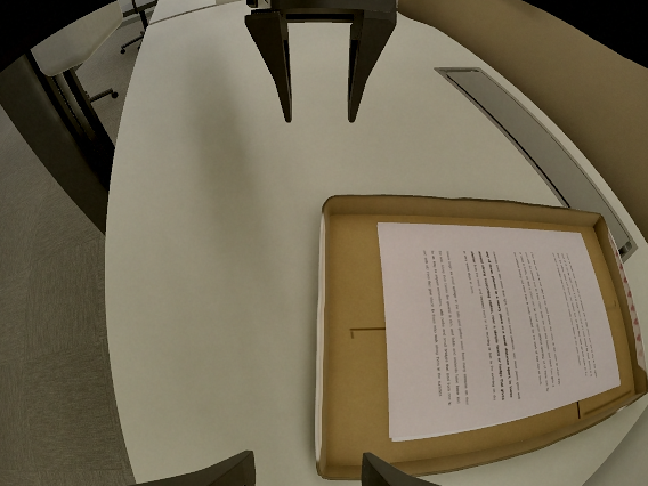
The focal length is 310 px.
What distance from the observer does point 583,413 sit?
21.0cm

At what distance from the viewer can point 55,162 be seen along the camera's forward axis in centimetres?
41.0

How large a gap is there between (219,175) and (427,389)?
0.33 meters

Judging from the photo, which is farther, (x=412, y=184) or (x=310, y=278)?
(x=412, y=184)

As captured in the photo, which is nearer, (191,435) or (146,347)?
(191,435)

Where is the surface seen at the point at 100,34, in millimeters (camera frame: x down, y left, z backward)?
(-292, 307, -282)

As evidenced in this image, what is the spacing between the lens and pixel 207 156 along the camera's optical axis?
0.39 metres

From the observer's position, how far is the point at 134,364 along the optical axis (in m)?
0.25

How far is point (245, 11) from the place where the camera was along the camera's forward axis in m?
0.72

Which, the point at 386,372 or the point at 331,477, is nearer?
the point at 331,477

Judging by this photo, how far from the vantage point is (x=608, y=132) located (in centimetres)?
38.2

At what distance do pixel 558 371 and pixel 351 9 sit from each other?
14.12 inches

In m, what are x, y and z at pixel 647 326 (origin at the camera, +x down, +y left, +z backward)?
(0.118, -0.473, -0.262)

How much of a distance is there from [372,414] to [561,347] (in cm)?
21.7

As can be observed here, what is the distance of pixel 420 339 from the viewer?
0.26m

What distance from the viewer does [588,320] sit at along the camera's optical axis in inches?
10.34

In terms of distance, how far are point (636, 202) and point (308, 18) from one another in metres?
0.62
